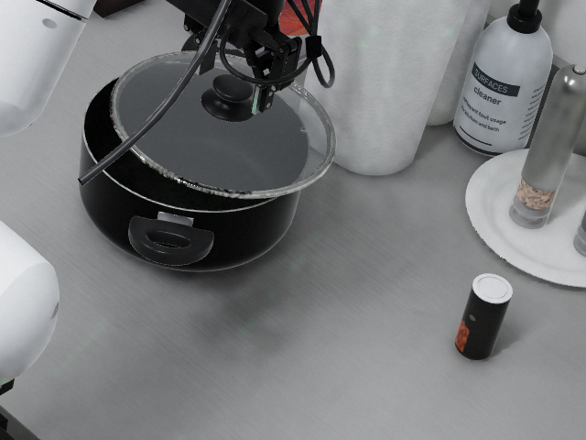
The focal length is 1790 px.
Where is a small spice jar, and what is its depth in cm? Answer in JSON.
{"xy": [475, 335], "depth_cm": 182.6}
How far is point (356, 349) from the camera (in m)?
1.837
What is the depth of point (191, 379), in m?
1.771
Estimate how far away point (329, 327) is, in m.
1.854
